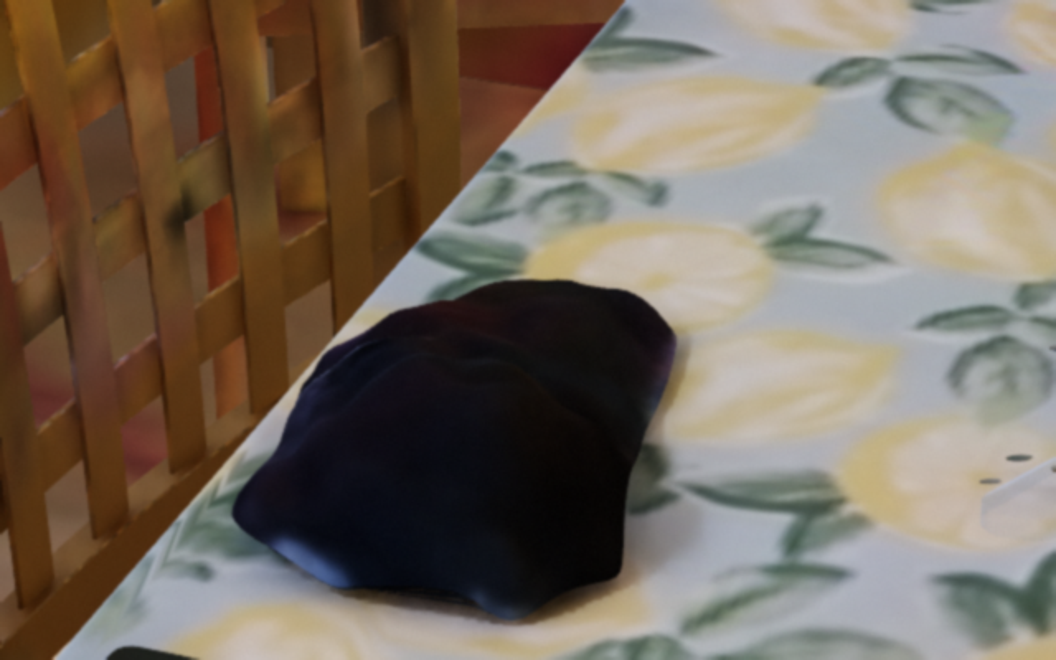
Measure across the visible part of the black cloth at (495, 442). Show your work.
True span ≈ 9.7 cm
Edges: (298, 393), (630, 476)
Apparent span = √((630 − 298)² + (476 − 393)²) = 342 px
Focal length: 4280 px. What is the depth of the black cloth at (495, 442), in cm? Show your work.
Depth = focal length × true span ÷ apparent span = 4280 × 9.7 ÷ 342 = 121.4 cm
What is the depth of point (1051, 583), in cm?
115.4
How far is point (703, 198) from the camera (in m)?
1.359
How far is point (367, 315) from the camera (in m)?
1.292
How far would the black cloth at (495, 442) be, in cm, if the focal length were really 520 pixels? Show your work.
Depth = focal length × true span ÷ apparent span = 520 × 9.7 ÷ 342 = 14.7 cm
